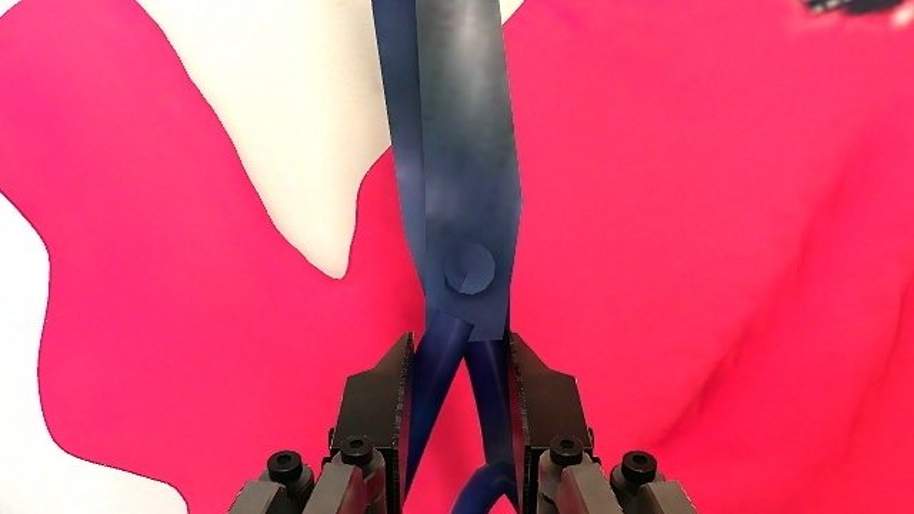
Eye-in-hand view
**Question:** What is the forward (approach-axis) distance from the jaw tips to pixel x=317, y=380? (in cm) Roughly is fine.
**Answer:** Roughly 6cm

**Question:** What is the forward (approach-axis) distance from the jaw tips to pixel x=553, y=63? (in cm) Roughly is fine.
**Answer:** Roughly 11cm

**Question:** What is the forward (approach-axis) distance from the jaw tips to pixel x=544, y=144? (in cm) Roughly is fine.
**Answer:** Roughly 10cm

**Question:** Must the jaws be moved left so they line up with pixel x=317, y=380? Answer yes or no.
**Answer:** Yes

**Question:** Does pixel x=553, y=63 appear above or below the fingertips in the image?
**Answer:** Above

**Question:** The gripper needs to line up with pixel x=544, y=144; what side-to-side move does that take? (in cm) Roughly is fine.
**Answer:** Right by 3cm

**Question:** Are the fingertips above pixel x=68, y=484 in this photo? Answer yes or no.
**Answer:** Yes

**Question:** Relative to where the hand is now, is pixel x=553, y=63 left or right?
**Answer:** Right

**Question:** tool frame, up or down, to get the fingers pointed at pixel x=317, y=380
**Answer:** Down

